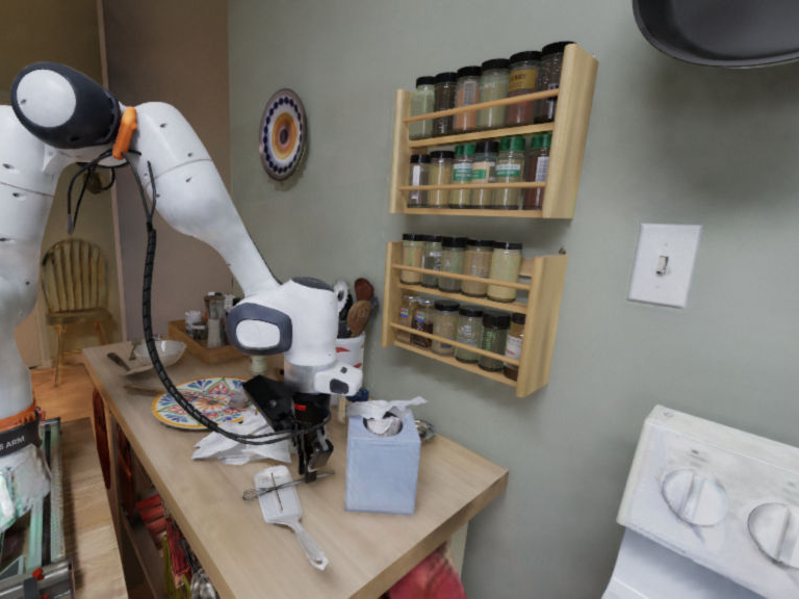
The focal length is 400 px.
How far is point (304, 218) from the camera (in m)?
1.213
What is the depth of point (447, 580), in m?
0.647
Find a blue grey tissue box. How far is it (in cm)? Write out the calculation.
Pixel: (383, 471)
Opposite edges: (346, 458), (419, 462)
Apparent span = √((419 − 346)² + (462 − 458)²) = 73 px
Real span ≈ 11.5 cm
Depth = focal length × real span ÷ apparent span = 400 × 11.5 ÷ 73 = 63.0 cm
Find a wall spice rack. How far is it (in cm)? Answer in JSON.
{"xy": [571, 149], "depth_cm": 59.7}
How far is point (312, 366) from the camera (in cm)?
62.7
